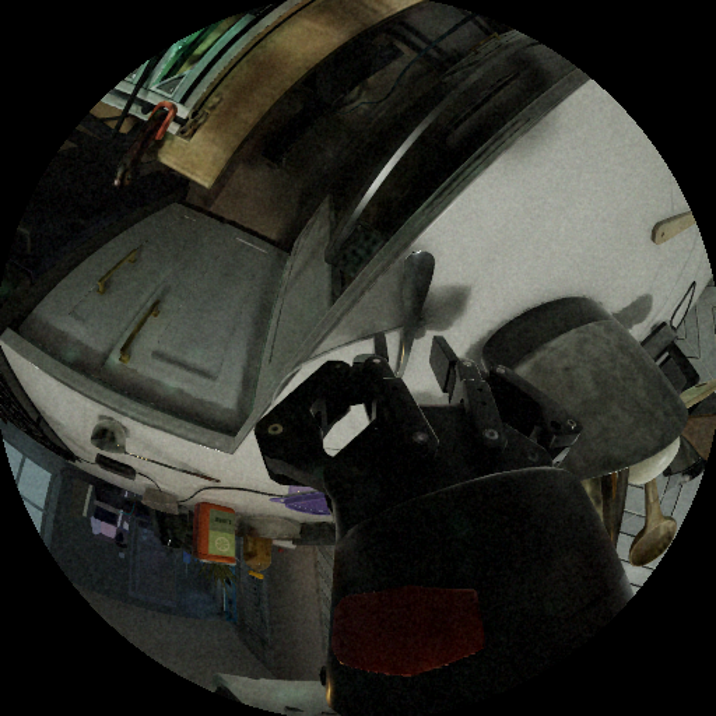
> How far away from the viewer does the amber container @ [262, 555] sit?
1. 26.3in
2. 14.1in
1
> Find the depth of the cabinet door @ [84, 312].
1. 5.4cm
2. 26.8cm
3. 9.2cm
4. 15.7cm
2
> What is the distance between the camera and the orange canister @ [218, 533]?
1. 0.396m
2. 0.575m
2
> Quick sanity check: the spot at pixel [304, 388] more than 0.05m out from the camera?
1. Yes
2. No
1
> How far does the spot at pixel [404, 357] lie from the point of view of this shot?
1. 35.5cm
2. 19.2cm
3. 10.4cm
2
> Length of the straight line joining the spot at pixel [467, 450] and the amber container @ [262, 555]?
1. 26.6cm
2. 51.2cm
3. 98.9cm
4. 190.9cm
3
